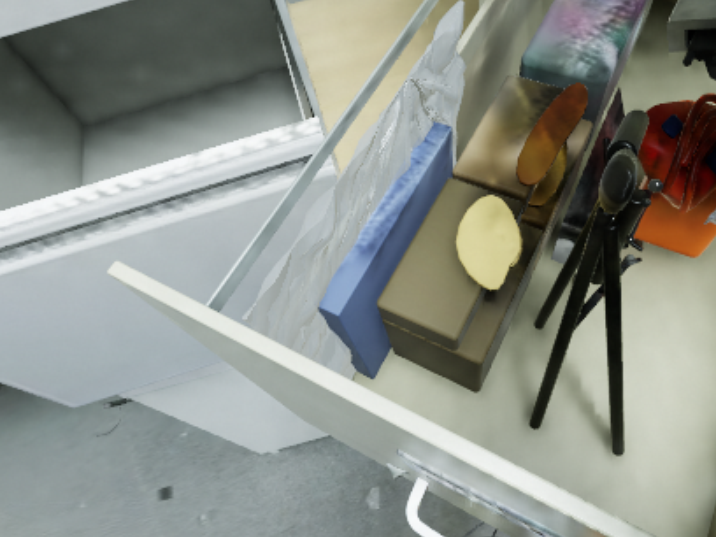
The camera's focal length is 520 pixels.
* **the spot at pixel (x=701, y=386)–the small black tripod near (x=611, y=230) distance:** 23.1cm.
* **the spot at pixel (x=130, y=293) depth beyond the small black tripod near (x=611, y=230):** 16.9cm.
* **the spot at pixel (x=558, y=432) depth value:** 42.3cm.
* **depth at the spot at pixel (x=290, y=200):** 29.2cm.
